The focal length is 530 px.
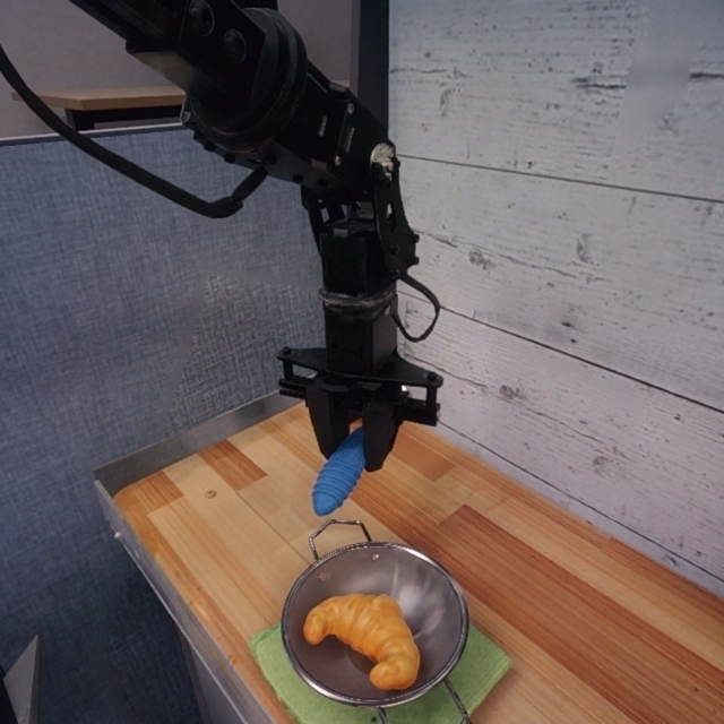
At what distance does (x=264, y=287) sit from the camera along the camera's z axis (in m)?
0.486

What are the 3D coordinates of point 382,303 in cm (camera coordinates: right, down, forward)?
(1.1, -3.1, 28.7)

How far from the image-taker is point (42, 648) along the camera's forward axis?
1.435 feet

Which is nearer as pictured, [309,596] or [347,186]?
[347,186]

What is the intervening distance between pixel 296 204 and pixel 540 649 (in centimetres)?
39.0

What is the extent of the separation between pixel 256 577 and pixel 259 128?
0.882 ft

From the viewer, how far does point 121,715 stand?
0.515 metres

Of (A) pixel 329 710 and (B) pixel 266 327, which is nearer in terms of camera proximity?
(A) pixel 329 710

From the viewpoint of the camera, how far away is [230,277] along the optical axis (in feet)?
1.505

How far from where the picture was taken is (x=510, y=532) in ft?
1.209

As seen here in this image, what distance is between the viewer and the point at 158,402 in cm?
44.6

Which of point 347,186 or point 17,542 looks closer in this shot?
point 347,186

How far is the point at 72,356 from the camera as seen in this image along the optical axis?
387mm

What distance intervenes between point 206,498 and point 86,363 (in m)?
0.134

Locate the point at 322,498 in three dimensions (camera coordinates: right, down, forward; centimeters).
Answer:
(-2.1, 7.5, 29.2)

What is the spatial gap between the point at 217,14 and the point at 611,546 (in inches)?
14.45

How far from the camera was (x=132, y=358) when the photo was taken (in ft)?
1.375
